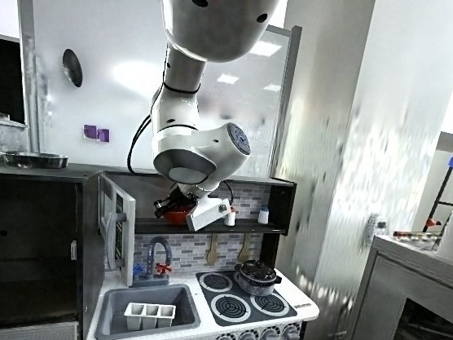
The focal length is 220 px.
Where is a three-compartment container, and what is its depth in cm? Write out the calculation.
Location: (165, 319)
Edges: (125, 315), (171, 318)
Size in the image = sqrt((171 - 125)^2 + (318 - 315)^2) = 46 px
Real size ≈ 12.5 cm
Distance = focal length * real size / size in the image = 220 * 12.5 / 46 = 59.8 cm
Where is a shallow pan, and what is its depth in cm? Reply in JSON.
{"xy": [53, 161], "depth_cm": 44.9}
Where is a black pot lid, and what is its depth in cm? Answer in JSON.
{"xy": [259, 273], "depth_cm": 69.3}
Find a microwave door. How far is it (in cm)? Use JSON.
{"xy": [116, 239], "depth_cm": 40.9}
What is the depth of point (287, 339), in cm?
62.4
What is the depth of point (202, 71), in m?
0.343
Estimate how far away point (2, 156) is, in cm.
41.6
